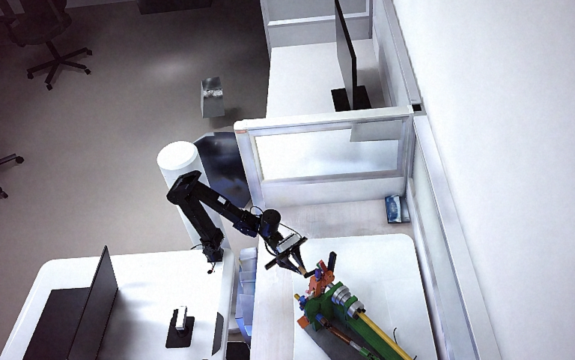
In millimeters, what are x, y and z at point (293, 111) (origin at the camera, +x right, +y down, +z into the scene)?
(33, -350, 2349)

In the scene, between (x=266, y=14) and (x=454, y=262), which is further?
(x=266, y=14)

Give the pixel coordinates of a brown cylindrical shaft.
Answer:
(338, 333)

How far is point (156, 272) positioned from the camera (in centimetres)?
174.2

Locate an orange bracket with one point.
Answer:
(314, 285)

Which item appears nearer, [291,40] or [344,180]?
[344,180]

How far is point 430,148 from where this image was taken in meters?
1.434

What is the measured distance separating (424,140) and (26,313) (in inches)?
60.62

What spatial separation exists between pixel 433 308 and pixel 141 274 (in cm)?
105.7

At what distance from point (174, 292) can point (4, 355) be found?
602 mm

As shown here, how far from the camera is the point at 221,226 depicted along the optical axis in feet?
6.511

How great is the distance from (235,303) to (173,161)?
38.62 inches

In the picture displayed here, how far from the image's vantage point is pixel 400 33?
1.911 m

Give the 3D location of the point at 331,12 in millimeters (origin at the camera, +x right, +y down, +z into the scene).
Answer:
(252, -963, 2645)

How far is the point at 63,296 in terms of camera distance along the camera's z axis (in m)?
1.695

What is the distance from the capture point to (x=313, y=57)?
2675mm

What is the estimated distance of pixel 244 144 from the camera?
1.661 meters

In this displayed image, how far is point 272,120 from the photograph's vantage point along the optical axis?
1620 mm

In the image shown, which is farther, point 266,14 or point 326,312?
point 266,14
